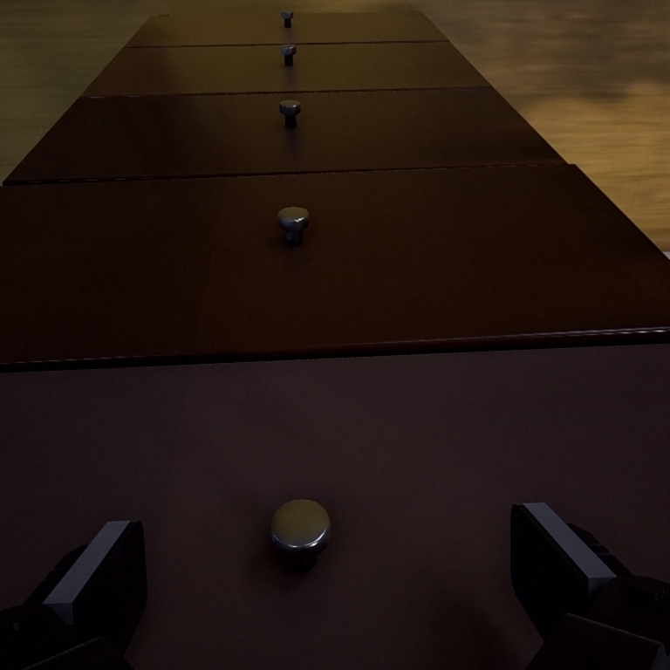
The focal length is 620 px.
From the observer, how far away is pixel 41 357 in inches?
9.37

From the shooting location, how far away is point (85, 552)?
0.122 m

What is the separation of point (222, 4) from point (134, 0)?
12.0 centimetres

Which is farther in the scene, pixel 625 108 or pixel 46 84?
pixel 625 108

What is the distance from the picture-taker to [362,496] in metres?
0.186

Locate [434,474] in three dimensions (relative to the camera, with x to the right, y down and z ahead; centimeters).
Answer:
(3.1, 4.3, 19.3)

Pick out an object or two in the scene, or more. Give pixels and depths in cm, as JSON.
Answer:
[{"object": "cabinet drawer", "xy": [321, 34], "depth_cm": 69.8}]

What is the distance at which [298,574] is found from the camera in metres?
0.165

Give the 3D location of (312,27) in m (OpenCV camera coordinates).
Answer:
(-0.026, -0.363, 0.728)

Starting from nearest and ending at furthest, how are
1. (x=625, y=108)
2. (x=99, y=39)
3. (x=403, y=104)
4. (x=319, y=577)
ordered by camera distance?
(x=319, y=577)
(x=403, y=104)
(x=99, y=39)
(x=625, y=108)

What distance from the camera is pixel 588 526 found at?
177 millimetres

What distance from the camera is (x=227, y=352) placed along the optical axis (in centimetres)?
24.0

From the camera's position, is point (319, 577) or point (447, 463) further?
point (447, 463)

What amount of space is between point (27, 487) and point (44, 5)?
0.888 metres

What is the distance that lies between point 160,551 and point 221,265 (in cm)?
15.2

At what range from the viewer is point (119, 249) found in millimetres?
305

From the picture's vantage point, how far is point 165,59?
610mm

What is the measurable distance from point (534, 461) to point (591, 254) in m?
0.140
